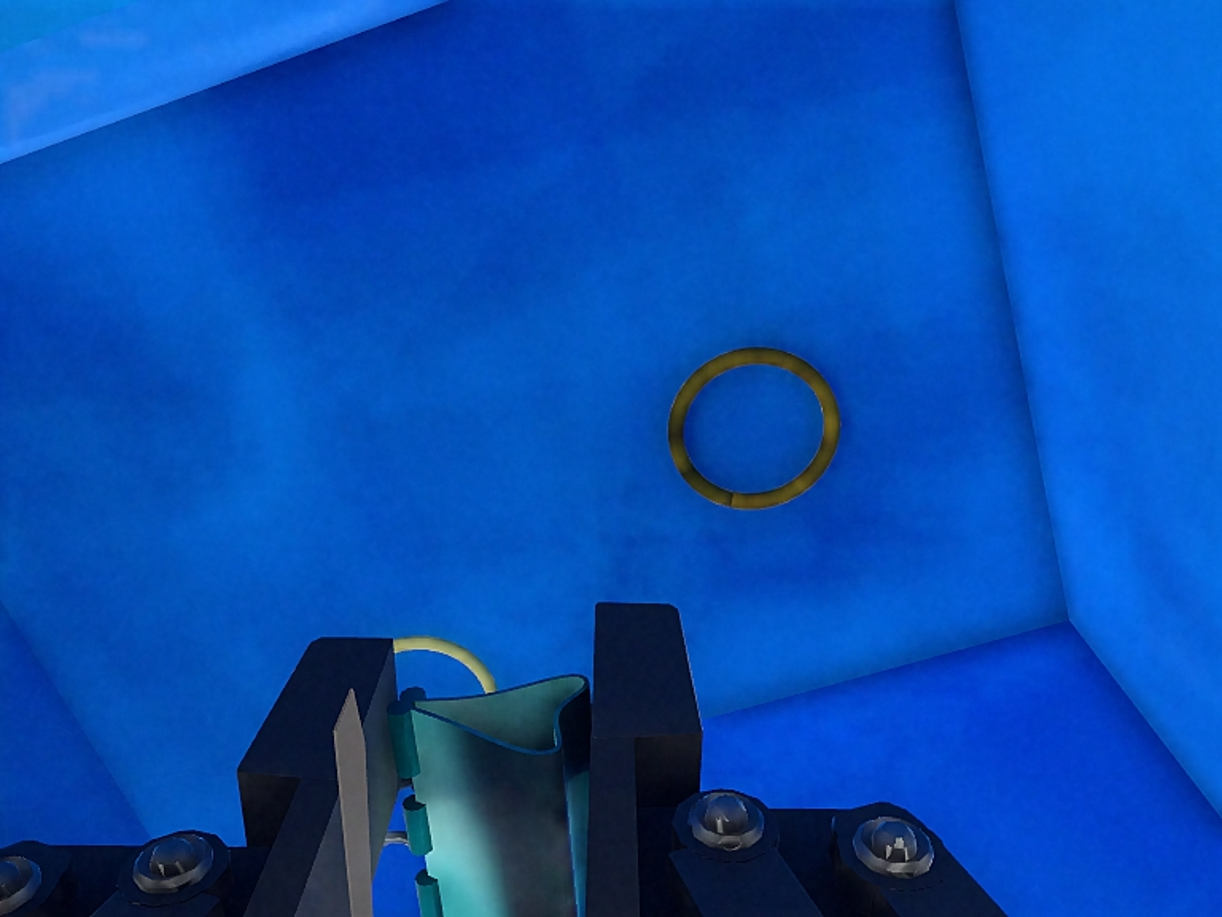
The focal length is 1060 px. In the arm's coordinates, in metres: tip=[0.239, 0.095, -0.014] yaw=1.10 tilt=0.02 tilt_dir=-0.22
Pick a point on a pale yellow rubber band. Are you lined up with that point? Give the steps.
Pale yellow rubber band: at (454, 647)
Spot straight below the gripper: (525, 505)
Offset right in the picture ≈ -0.010 m
Offset up in the picture ≈ -0.021 m
Picture right, in the arm's axes = (cos(yaw), sin(yaw)) = (cos(1.10), sin(1.10)) = (0.454, 0.891)
Picture up, in the arm's axes = (-sin(yaw), cos(yaw)) = (-0.891, 0.454)
Move = offset right * picture right + offset up * picture up = -0.010 * (0.454, 0.891) + (-0.021) * (-0.891, 0.454) = (0.014, -0.018) m
Target = tip + move = (0.239, 0.095) + (0.014, -0.018) = (0.253, 0.077) m
Distance to move = sqrt(0.014^2 + (-0.018)^2) = 0.023 m
Lined up (within 0.02 m)? 0.023 >= 0.02, so no
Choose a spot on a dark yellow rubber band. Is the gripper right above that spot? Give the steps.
Dark yellow rubber band: at (797, 366)
Spot straight below the gripper: (525, 505)
Offset right in the picture ≈ 0.032 m
Offset up in the picture ≈ 0.019 m
Picture right, in the arm's axes = (cos(yaw), sin(yaw)) = (cos(1.10), sin(1.10)) = (0.454, 0.891)
Picture up, in the arm's axes = (-sin(yaw), cos(yaw)) = (-0.891, 0.454)
Move = offset right * picture right + offset up * picture up = 0.032 * (0.454, 0.891) + 0.019 * (-0.891, 0.454) = (-0.002, 0.037) m
Target = tip + move = (0.239, 0.095) + (-0.002, 0.037) = (0.237, 0.132) m
Distance to move = sqrt((-0.002)^2 + 0.037^2) = 0.037 m
Lined up (within 0.02 m)? 0.037 >= 0.02, so no
